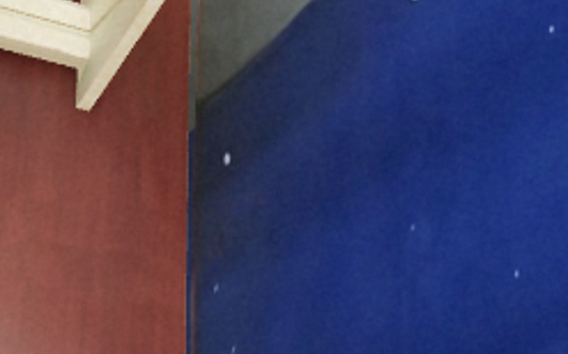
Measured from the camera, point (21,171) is 101.2cm away.
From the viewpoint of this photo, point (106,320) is 100.6cm away.
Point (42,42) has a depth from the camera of 104.1cm.
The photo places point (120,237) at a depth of 104.1cm.
